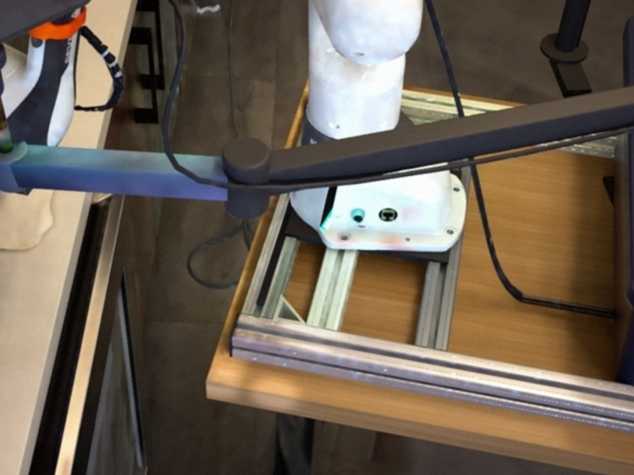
Q1. Work out how far the spot at pixel column 631, row 454 is from the camera's viewpoint. Use metres.
A1. 1.14

Q2. Is the distance from the camera to the spot at pixel column 404, row 40 smaller than the distance from the camera to the spot at pixel column 454, row 316? Reply YES or NO.
A2. YES.

Q3. Could you tell me how far apart the spot at pixel column 65, row 302 and the spot at pixel column 454, row 316 really are? Use metres.
A3. 0.48

